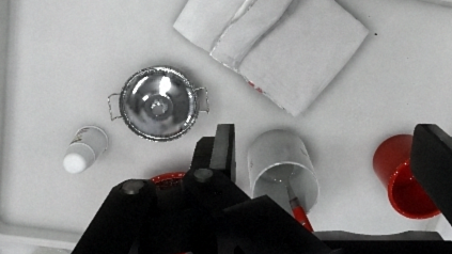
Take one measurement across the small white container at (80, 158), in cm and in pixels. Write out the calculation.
Actual span: about 4.1 cm
Opposite edges: (72, 138), (96, 160)
Span in pixels = sqrt((96 - 72)^2 + (160 - 138)^2) = 33 px
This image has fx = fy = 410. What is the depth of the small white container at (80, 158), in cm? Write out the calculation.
Depth = focal length * actual span / span in pixels = 410 * 4.1 / 33 = 50.9 cm
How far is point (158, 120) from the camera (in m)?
0.51
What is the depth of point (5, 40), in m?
0.51
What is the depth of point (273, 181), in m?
0.58
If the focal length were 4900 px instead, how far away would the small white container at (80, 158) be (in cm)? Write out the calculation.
Depth = focal length * actual span / span in pixels = 4900 * 4.1 / 33 = 608.8 cm
